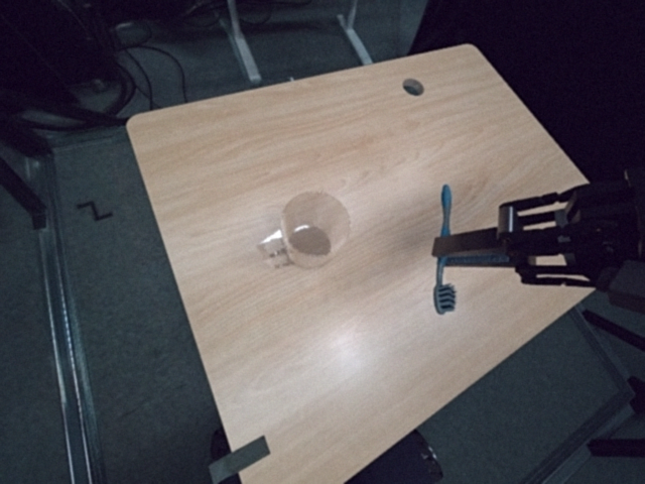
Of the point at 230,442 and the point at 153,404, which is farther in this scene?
the point at 153,404

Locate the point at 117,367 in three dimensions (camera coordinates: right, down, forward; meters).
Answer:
(-0.726, 0.444, 0.750)

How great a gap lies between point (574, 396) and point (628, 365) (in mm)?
392

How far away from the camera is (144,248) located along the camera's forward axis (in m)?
0.88

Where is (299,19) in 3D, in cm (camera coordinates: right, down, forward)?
(-15.4, -151.2, 144.3)

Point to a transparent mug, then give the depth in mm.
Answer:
(302,231), 327 mm

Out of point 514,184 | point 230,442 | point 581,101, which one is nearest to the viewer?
point 230,442

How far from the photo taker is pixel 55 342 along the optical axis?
2.316ft

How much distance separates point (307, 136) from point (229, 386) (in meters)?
0.40

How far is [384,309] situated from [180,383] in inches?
33.73

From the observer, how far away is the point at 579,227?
133 millimetres

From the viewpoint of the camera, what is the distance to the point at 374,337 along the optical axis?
30.1cm

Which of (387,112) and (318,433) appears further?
(387,112)

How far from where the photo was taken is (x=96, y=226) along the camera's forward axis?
874 millimetres

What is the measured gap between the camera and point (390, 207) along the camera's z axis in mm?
366

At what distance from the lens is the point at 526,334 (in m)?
0.34

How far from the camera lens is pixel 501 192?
0.41 meters

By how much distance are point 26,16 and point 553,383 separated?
2.61 metres
